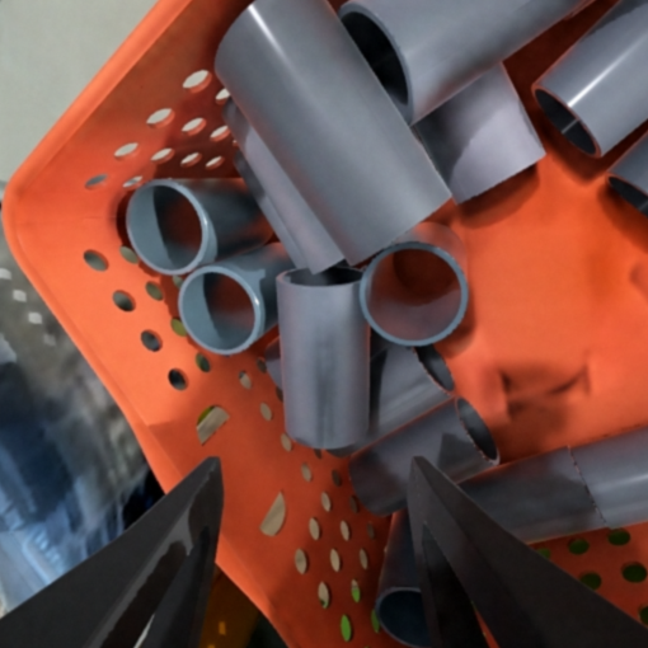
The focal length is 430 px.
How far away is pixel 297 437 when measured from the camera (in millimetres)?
147

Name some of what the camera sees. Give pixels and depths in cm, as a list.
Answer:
- grey short pipe (320, 386): 13.6 cm

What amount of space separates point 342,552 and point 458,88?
0.16m

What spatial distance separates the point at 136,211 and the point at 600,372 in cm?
18.1

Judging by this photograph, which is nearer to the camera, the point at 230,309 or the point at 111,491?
the point at 230,309

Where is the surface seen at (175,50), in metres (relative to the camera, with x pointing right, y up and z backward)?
(-0.033, 0.060, -0.095)

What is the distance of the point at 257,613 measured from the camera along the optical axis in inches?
11.33

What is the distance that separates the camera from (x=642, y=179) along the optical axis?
122 mm

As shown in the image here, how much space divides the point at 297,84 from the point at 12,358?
0.24 metres

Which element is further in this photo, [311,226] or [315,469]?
[315,469]

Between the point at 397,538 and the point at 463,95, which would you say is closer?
the point at 463,95

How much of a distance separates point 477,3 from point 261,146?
62 mm

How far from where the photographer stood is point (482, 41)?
0.10 meters

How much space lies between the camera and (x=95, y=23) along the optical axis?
16.35 inches

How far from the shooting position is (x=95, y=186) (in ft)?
0.43

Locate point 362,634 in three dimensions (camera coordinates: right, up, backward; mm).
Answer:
(14, -115, -159)

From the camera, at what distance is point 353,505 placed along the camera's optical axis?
22.6cm

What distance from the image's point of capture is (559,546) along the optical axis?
0.17 m
